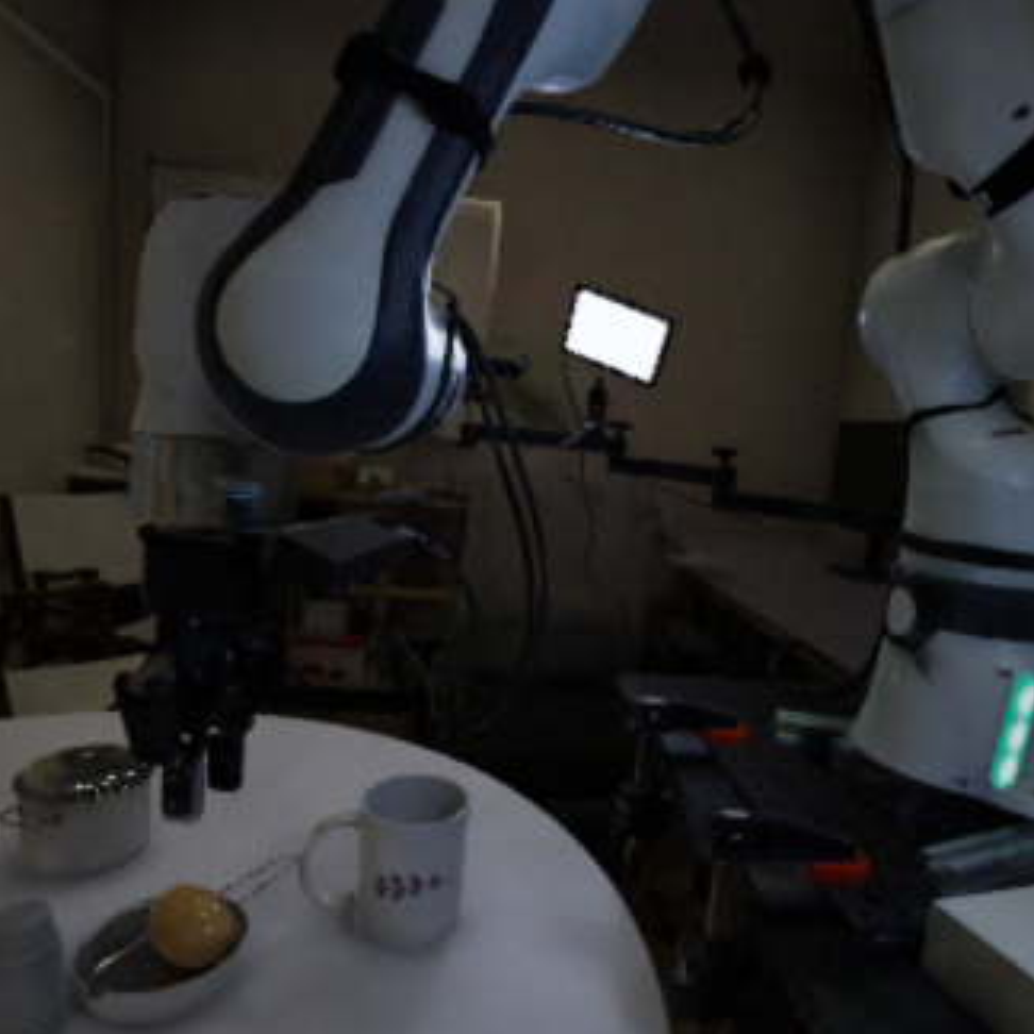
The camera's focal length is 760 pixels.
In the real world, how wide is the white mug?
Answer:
The white mug: about 11.9 cm.
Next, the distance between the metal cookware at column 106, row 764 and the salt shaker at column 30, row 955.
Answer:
Around 19.8 cm, point to point.
